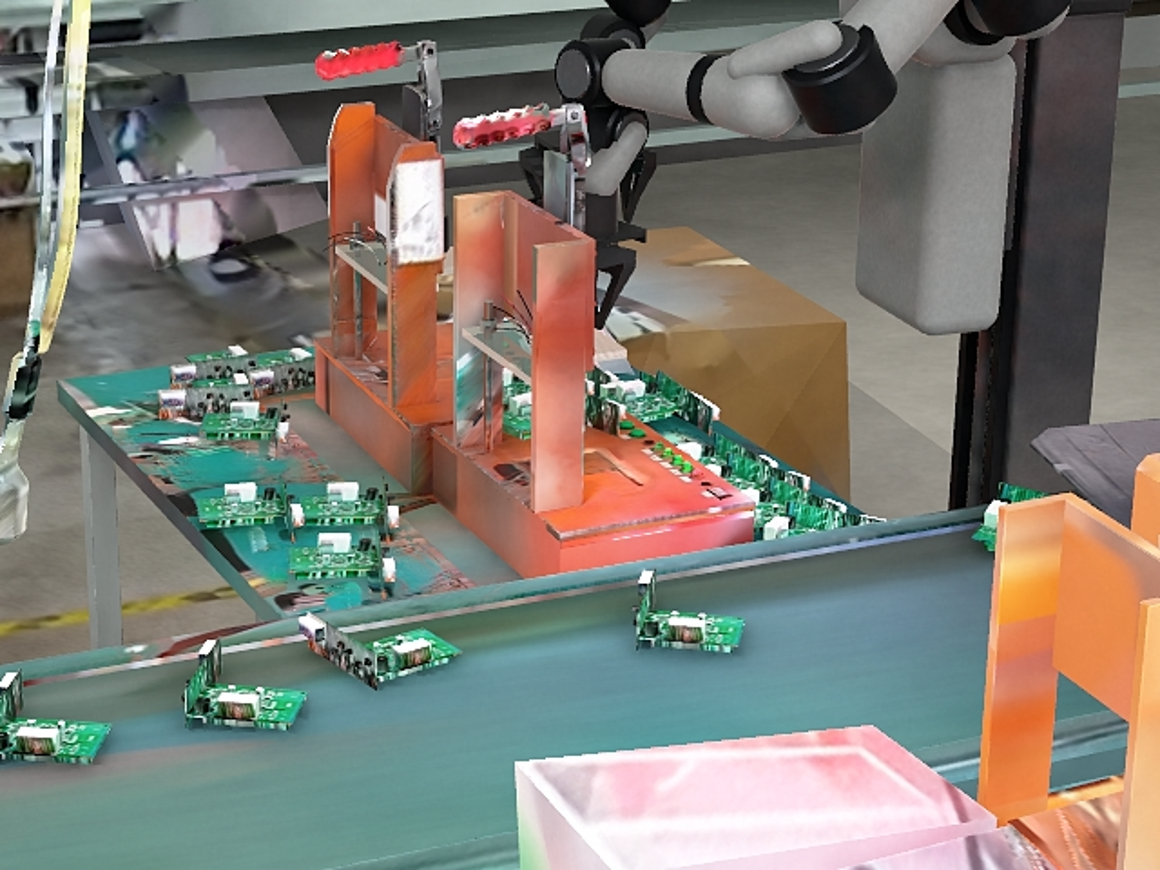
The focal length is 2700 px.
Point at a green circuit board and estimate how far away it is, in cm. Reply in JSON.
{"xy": [599, 412], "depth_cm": 265.2}
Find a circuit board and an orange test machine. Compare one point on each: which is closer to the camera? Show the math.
Circuit board: pixel (415, 646), depth ≈ 217.7 cm
Orange test machine: pixel (392, 183), depth ≈ 262.9 cm
Depths: 217.7 < 262.9
Answer: circuit board
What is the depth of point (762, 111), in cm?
237.0
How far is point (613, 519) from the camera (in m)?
2.437
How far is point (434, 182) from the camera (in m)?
2.647
